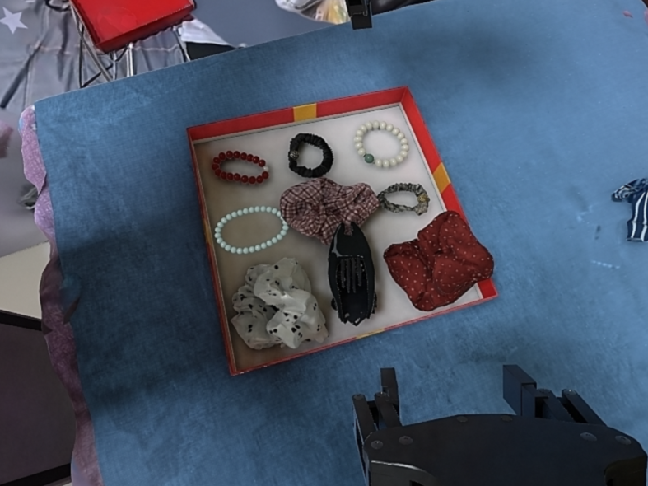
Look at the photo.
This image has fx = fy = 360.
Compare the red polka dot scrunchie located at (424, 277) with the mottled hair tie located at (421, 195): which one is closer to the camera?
The red polka dot scrunchie is the nearer one.

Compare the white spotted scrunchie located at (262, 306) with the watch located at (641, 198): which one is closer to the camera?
The white spotted scrunchie is the nearer one.

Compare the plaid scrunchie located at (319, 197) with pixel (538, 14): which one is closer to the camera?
The plaid scrunchie located at (319, 197) is the nearer one.

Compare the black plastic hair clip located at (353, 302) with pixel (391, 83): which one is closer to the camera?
The black plastic hair clip located at (353, 302) is the nearer one.

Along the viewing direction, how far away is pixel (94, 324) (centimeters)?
About 35.9 centimeters.

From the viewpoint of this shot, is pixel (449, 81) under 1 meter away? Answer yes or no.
yes

